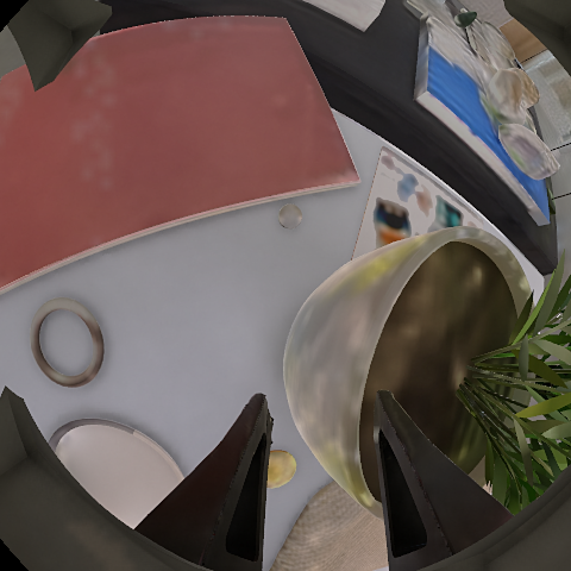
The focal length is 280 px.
Input: closest to fingertips? pixel <79, 118> / the ring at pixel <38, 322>
Output: The ring.
Input: Is the red notebook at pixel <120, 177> at a distance of less than 300 millimeters from the tips of the gripper fingers?
Output: Yes.
Input: How far sideways must you move the gripper to be aligned with pixel <184, 54>?
Output: 134 millimeters left.
Input: fingertips to pixel <443, 302>, forward component along the approach axis only?
Output: 51 millimeters.
Input: sideways and vertical correction to aim the gripper at pixel <443, 302>?
Output: 66 millimeters right, then 11 millimeters up.
Input: Looking at this wrist-camera photo, should the end effector go up or down to be pointed right at pixel <184, 54>?
Output: Up.
